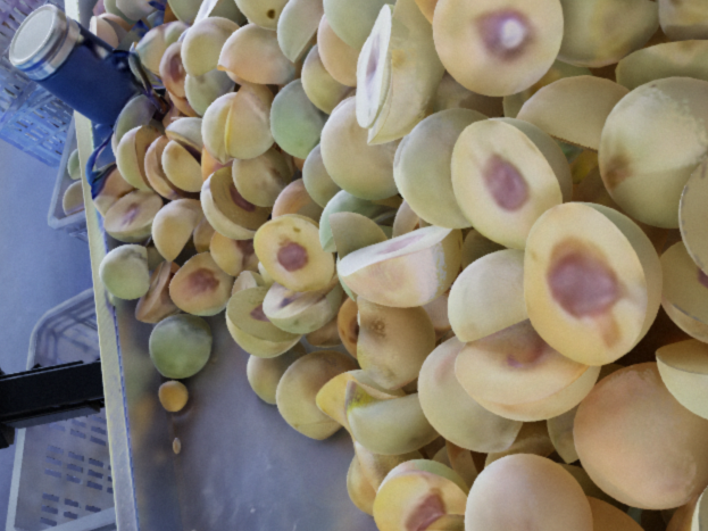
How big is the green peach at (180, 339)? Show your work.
True span ≈ 6.4 cm
Edges: (180, 313), (180, 378)
Apparent span = 378 − 313 = 65 px
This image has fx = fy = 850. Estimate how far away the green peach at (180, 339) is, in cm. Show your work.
Depth = focal length × true span / apparent span = 850 × 6.4 / 65 = 83.7 cm
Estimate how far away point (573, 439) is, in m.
0.404
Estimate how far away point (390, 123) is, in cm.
45.3
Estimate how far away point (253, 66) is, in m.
0.677
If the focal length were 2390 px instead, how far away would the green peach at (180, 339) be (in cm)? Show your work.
Depth = focal length × true span / apparent span = 2390 × 6.4 / 65 = 235.3 cm
